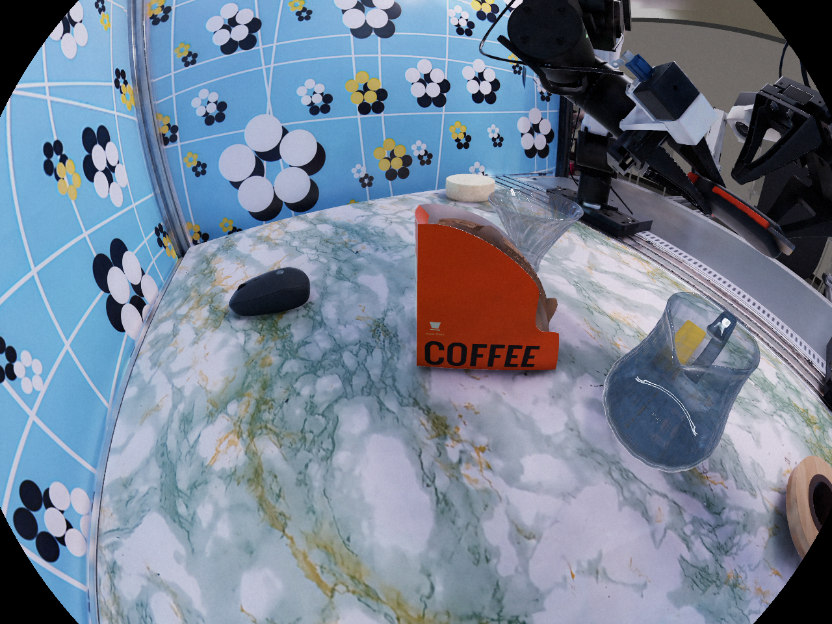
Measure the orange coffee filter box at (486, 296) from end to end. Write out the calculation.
Actual size ~ 12.0 cm
Edge pixels: (486, 219), (486, 369)
Apparent size = 369 - 219 = 150 px
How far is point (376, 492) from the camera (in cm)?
17.0
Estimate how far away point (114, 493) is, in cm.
13.8
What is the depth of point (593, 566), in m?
0.117
